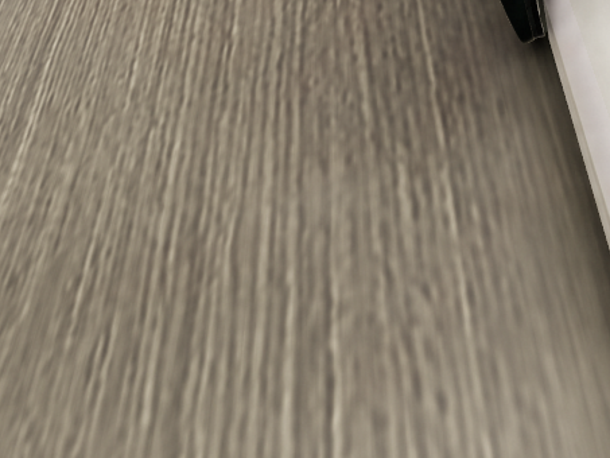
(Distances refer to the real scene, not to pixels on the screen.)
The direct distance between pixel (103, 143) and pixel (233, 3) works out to 5 cm.
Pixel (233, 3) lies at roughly 18 cm from the camera.
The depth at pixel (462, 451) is 11 cm.
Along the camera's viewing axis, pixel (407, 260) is 13 cm out.
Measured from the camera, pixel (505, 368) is 11 cm away.
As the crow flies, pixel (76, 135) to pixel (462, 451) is 13 cm.
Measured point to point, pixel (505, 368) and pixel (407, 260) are 3 cm apart.
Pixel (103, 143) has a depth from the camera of 18 cm.
